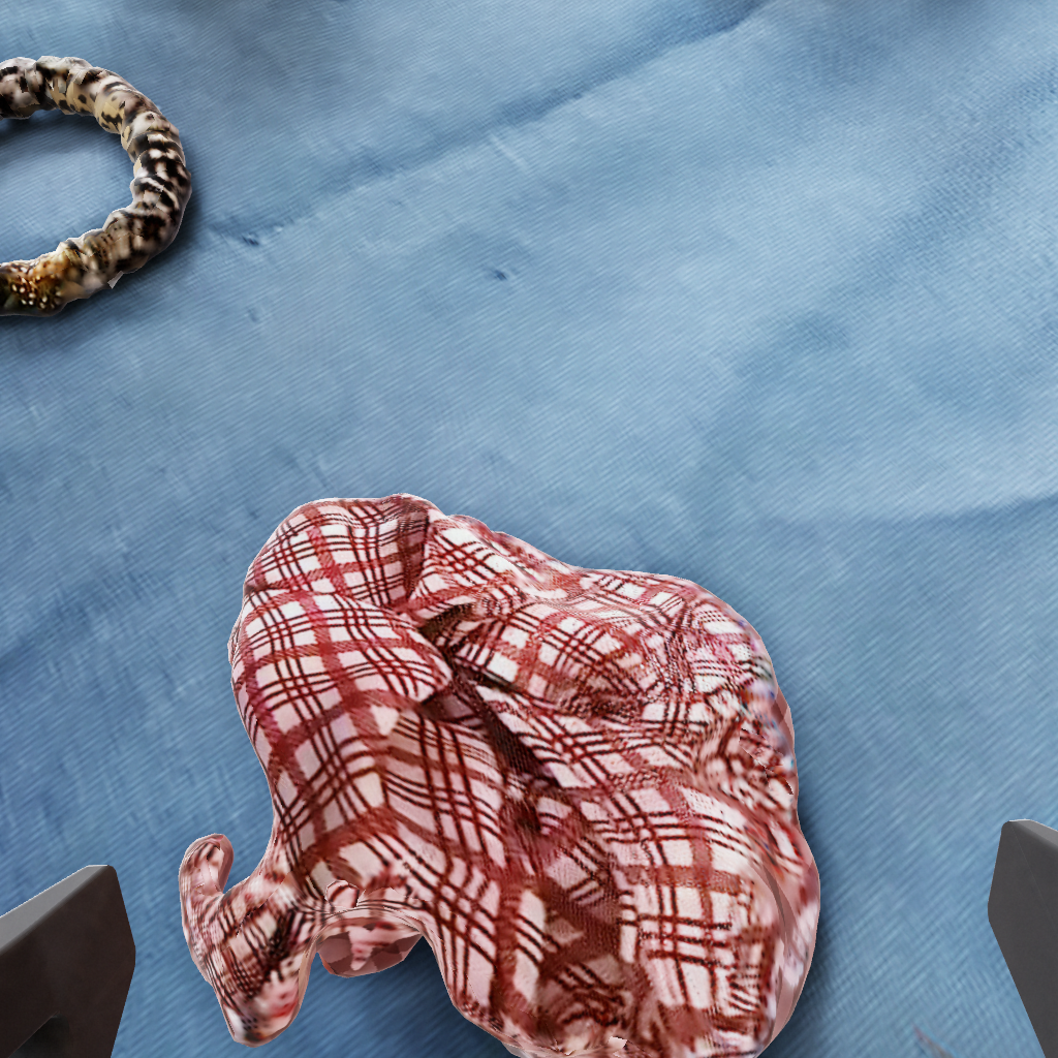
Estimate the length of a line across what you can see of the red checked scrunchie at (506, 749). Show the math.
True size ≈ 7.1 cm
Edge pixels: (493, 1037), (513, 536)
Size in the image = √((513 - 493)² + (1037 - 536)²) = 501 px
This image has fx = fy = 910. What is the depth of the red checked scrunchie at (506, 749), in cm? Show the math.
Distance = focal length · true size / size in the image = 910 · 7.1 / 501 = 12.9 cm
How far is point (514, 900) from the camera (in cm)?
11.3
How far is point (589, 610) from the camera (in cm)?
13.7
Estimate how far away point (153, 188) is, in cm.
18.5
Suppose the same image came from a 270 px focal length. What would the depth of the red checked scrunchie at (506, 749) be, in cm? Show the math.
Distance = focal length · true size / size in the image = 270 · 7.1 / 501 = 3.8 cm
